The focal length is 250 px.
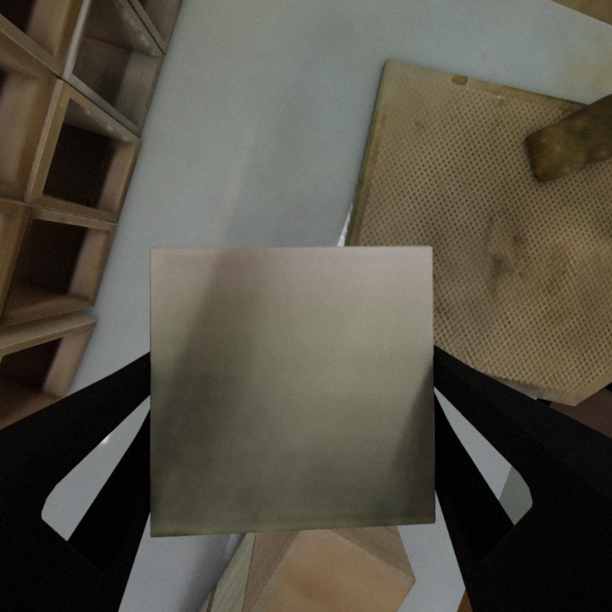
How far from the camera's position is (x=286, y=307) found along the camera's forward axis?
0.259 feet

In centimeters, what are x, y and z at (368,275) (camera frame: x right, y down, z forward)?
(1.9, -1.2, 7.8)

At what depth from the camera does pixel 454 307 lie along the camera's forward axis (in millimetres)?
256

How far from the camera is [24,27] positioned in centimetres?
12.7

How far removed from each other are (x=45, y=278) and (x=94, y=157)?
5.02 inches

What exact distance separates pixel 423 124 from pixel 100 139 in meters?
0.319

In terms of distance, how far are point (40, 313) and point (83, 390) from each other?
0.210 metres

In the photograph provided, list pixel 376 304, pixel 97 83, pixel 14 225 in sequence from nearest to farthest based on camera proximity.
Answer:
pixel 376 304 → pixel 14 225 → pixel 97 83

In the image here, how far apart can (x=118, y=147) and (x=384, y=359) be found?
305 mm

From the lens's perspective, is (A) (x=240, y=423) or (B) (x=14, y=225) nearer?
(A) (x=240, y=423)

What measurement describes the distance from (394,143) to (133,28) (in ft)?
0.837

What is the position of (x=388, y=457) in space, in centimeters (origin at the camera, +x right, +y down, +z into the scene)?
(2.5, 4.3, 8.9)

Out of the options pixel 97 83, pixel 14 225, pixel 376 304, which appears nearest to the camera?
pixel 376 304

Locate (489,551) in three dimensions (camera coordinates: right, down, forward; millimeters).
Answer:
(48, 60, 80)

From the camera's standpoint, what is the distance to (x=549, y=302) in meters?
0.256

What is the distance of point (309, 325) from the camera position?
80 mm

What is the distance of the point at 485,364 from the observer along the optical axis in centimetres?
26.8

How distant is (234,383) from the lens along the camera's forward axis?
0.083 meters

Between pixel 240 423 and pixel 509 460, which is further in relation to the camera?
pixel 240 423

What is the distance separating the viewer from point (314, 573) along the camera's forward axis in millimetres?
212

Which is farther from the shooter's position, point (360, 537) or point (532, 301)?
point (532, 301)

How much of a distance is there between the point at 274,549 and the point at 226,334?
219 mm

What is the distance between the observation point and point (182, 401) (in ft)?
0.273
